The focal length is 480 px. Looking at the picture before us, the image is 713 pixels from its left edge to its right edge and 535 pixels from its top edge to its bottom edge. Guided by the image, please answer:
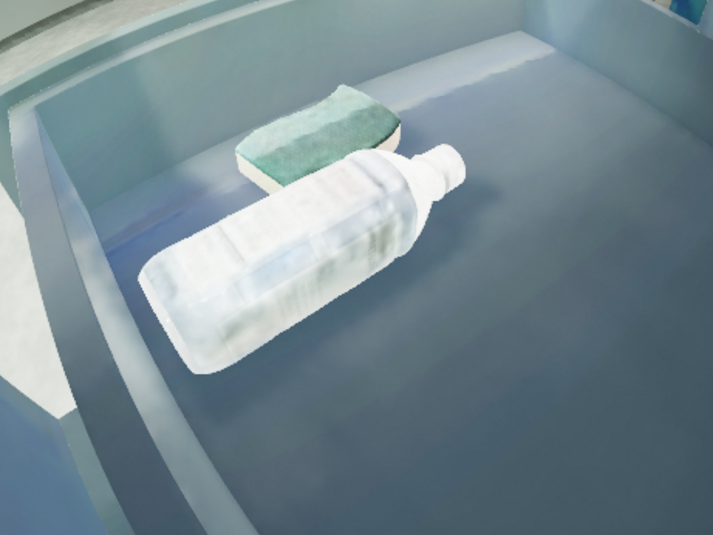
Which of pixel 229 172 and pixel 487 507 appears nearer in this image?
pixel 487 507

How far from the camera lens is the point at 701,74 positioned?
34.9 centimetres

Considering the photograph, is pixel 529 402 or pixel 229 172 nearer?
pixel 529 402

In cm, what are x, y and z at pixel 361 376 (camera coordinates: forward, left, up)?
(24.9, -0.2, -5.7)

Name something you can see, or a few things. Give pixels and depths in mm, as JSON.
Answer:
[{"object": "plastic bottle", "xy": [288, 255], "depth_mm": 227}]

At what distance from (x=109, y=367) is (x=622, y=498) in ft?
0.79

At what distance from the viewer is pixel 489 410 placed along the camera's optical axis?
234 mm

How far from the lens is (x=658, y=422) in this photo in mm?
222

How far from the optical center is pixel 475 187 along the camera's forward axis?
0.34 m

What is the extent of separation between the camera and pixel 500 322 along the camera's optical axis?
26.7 centimetres

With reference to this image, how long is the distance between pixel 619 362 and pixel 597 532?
101mm

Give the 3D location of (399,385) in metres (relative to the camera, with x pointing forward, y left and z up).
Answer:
(0.245, -0.022, -0.062)

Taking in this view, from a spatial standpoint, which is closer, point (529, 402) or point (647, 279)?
point (529, 402)

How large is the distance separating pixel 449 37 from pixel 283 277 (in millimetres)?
352

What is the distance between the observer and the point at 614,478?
0.21 metres

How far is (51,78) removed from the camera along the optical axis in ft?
0.86

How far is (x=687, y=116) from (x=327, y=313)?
40.7 cm

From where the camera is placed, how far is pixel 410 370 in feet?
0.82
